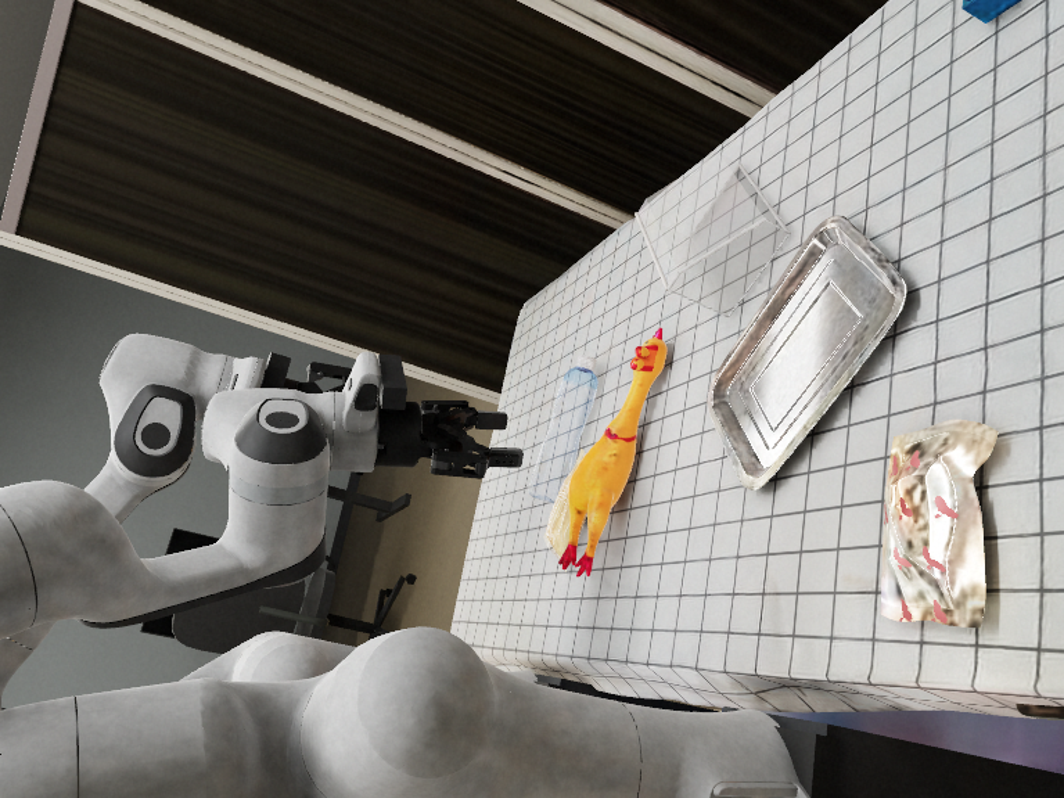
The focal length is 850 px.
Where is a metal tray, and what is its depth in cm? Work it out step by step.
Position in the image: (847, 291)
Endpoints: (724, 449), (876, 246)
Size in the image = √((876 − 724)² + (449 − 246)²) = 254 px
Actual size ≈ 25.6 cm
Depth = focal length × actual size / size in the image = 850 × 25.6 / 254 = 85.7 cm
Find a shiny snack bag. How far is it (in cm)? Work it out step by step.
Position in the image: (930, 503)
Endpoints: (929, 620), (945, 421)
Size in the image = √((945 − 929)² + (620 − 421)²) = 200 px
Actual size ≈ 15.2 cm
Depth = focal length × actual size / size in the image = 850 × 15.2 / 200 = 64.6 cm
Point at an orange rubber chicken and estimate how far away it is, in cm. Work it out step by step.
Position in the image: (590, 480)
Endpoints: (563, 569), (659, 326)
Size in the image = √((659 − 563)² + (569 − 326)²) = 261 px
Actual size ≈ 34.2 cm
Depth = focal length × actual size / size in the image = 850 × 34.2 / 261 = 111.4 cm
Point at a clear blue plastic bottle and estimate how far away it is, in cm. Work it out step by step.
Position in the image: (583, 378)
Endpoints: (543, 500), (585, 368)
Size in the image = √((585 − 543)² + (500 − 368)²) = 139 px
Actual size ≈ 20.7 cm
Depth = focal length × actual size / size in the image = 850 × 20.7 / 139 = 126.6 cm
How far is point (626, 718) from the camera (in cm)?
67.1
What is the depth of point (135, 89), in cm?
173.4
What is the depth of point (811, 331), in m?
0.87
